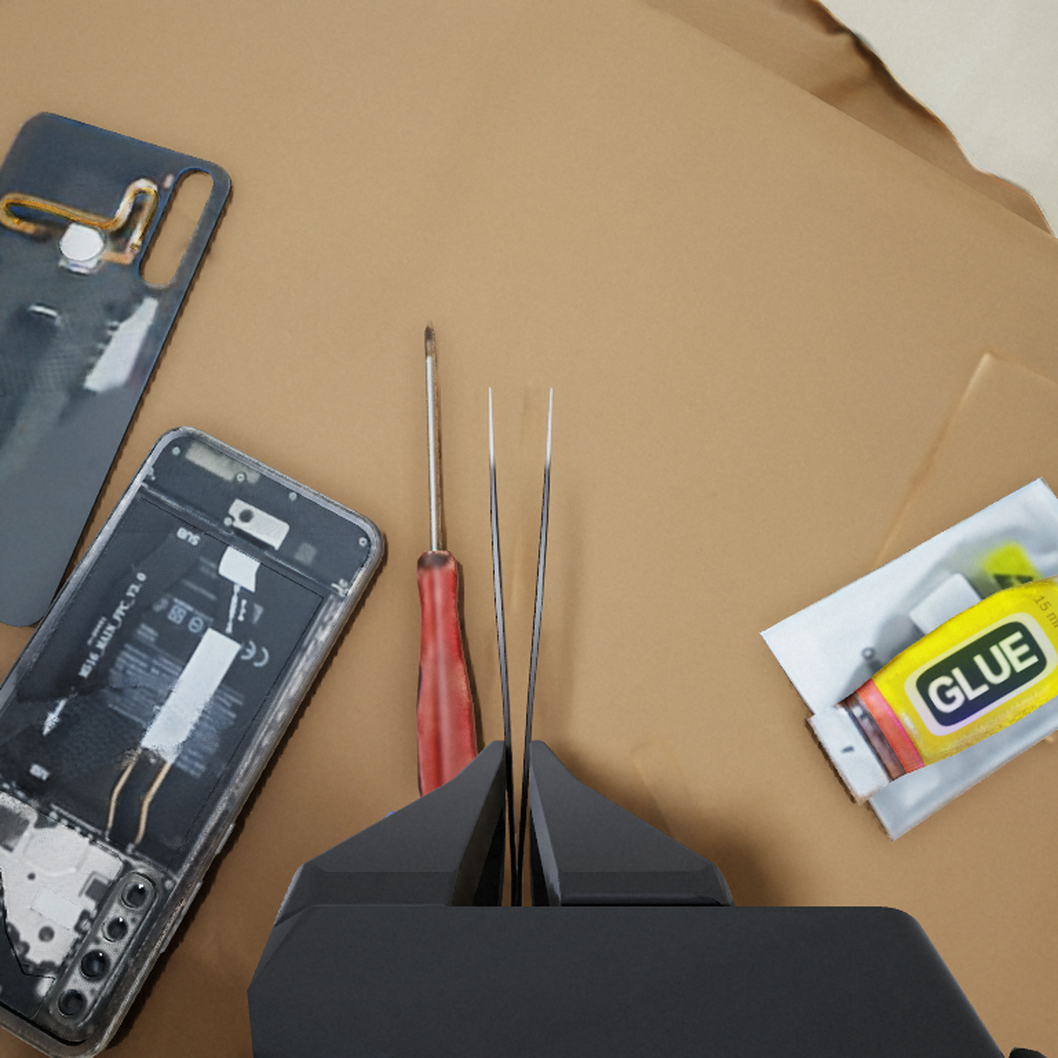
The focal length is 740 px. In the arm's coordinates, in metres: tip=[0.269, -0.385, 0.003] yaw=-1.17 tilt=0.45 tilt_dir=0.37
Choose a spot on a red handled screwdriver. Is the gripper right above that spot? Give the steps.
Red handled screwdriver: pixel (447, 751)
Going straight down, the gripper lands at: (518, 736)
Gap right in the picture ≈ -0.019 m
Gap up in the picture ≈ -0.002 m
Picture right, in the arm's axes = (cos(yaw), sin(yaw)) = (cos(-1.17), sin(-1.17)) = (0.390, -0.921)
Picture up, in the arm's axes = (-sin(yaw), cos(yaw)) = (0.921, 0.390)
Move = gap right · picture right + gap up · picture up = -0.019 · (0.390, -0.921) + (-0.002) · (0.921, 0.390) = (-0.009, 0.017) m
Target = tip + move = (0.269, -0.385) + (-0.009, 0.017) = (0.260, -0.368) m
Distance to move = √((-0.009)² + 0.017²) = 0.019 m
Lined up (within 0.02 m)? 0.019 < 0.02, so yes
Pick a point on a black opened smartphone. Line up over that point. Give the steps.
Black opened smartphone: pixel (97, 846)
Going straight down, the gripper lands at: (518, 736)
Gap right in the picture ≈ -0.113 m
Gap up in the picture ≈ -0.027 m
Picture right, in the arm's axes = (cos(yaw), sin(yaw)) = (cos(-1.17), sin(-1.17)) = (0.390, -0.921)
Picture up, in the arm's axes = (-sin(yaw), cos(yaw)) = (0.921, 0.390)
Move = gap right · picture right + gap up · picture up = -0.113 · (0.390, -0.921) + (-0.027) · (0.921, 0.390) = (-0.069, 0.094) m
Target = tip + move = (0.269, -0.385) + (-0.069, 0.094) = (0.200, -0.291) m
Distance to move = √((-0.069)² + 0.094²) = 0.117 m
Lined up before moving (within 0.02 m)? 0.117 ≥ 0.02, so no
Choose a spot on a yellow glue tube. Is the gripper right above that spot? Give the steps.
Yellow glue tube: pixel (869, 730)
Going straight down, the gripper lands at: (518, 736)
Gap right in the picture ≈ 0.098 m
Gap up in the picture ≈ 0.002 m
Picture right, in the arm's axes = (cos(yaw), sin(yaw)) = (cos(-1.17), sin(-1.17)) = (0.390, -0.921)
Picture up, in the arm's axes = (-sin(yaw), cos(yaw)) = (0.921, 0.390)
Move = gap right · picture right + gap up · picture up = 0.098 · (0.390, -0.921) + 0.002 · (0.921, 0.390) = (0.040, -0.089) m
Target = tip + move = (0.269, -0.385) + (0.040, -0.089) = (0.309, -0.474) m
Distance to move = √(0.040² + (-0.089)²) = 0.098 m
Lined up (within 0.02 m)? 0.098 ≥ 0.02, so no
